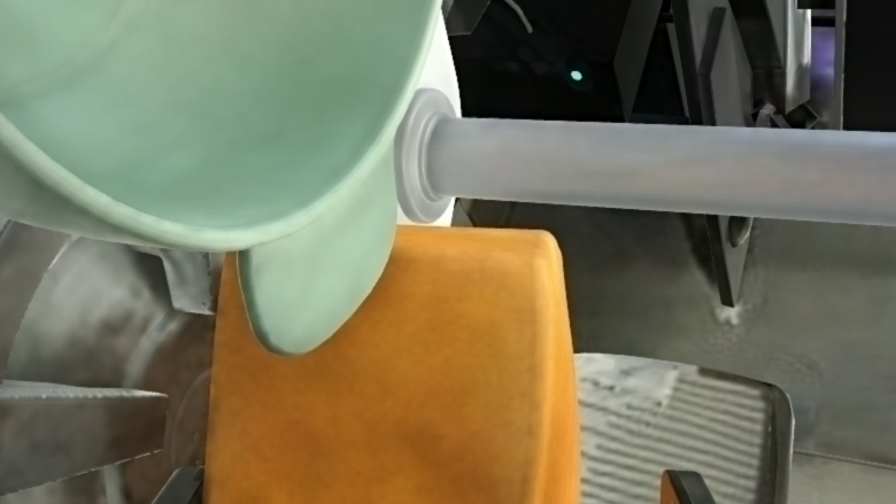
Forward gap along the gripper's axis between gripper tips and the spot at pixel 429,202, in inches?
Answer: 6.1 inches
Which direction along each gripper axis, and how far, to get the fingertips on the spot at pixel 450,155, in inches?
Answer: 0.1 inches right, 2.1 inches up, 5.7 inches forward
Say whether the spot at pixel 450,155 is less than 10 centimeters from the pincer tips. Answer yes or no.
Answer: No
